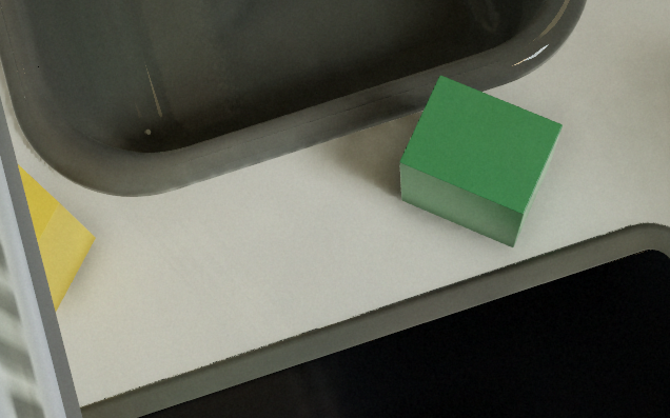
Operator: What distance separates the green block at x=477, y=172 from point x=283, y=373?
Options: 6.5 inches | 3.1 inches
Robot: 3.1 inches
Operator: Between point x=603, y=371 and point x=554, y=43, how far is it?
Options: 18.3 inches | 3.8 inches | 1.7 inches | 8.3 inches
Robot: 3.8 inches
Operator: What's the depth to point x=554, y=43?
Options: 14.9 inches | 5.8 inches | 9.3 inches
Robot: 14.9 inches
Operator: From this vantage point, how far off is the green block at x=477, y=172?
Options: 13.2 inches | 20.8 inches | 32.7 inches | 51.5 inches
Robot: 13.2 inches
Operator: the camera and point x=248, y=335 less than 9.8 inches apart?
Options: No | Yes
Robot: No
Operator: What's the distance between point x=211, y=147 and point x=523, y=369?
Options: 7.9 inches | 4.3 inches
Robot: 4.3 inches
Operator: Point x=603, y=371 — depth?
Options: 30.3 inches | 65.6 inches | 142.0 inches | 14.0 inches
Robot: 14.0 inches
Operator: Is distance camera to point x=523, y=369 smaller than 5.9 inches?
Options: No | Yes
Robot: No
